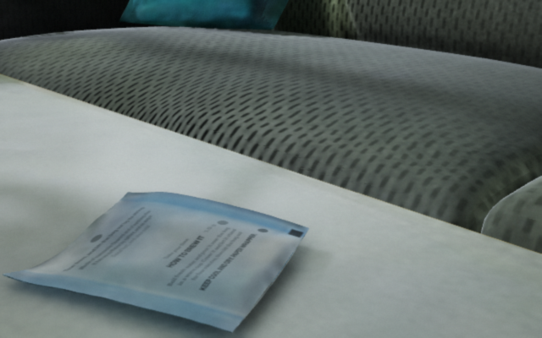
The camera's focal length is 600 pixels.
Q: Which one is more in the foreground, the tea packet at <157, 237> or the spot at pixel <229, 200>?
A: The tea packet at <157, 237>.
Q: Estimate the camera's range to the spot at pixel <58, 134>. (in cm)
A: 34.4 centimeters.
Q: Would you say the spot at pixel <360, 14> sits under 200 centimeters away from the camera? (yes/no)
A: Yes.
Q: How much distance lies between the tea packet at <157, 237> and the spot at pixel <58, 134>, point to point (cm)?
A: 16.9 centimeters.
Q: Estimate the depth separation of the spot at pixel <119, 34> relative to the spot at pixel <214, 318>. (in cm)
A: 65.2 centimeters.
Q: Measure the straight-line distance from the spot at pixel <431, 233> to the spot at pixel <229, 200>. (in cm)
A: 8.4 centimeters.
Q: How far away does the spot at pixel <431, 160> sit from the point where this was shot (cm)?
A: 39.8 centimeters.
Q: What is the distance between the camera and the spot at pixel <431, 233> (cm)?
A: 23.4 centimeters.
